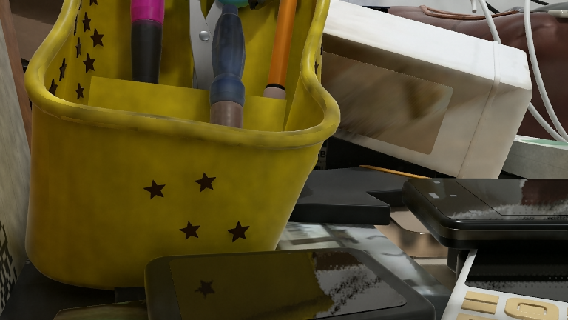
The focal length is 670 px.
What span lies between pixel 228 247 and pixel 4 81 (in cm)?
12.5

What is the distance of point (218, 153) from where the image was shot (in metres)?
0.223

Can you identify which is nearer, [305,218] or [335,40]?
[305,218]

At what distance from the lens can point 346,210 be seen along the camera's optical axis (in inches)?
11.53

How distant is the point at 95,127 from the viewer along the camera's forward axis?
21.5 cm

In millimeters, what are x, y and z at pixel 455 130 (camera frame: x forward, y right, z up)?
(358, 91, 16)

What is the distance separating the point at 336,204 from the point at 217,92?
0.071 meters

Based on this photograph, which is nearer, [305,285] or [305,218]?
[305,285]

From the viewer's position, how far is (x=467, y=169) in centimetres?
36.6

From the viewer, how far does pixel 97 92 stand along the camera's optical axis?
0.277 metres

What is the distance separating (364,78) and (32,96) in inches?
7.41

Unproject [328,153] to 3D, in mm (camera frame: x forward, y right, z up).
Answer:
(380, 25, 4)

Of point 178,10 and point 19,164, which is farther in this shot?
point 178,10

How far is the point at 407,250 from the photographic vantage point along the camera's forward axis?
29.2 centimetres

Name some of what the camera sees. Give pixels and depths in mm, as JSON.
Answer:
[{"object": "orange screwdriver", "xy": [274, 82], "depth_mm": 311}, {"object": "white charging cable", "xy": [543, 94], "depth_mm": 431}, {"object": "black touchscreen phone", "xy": [452, 208], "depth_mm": 231}]

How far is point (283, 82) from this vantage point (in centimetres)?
31.4

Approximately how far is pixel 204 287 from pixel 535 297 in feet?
0.299

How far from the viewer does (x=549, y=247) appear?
0.221m
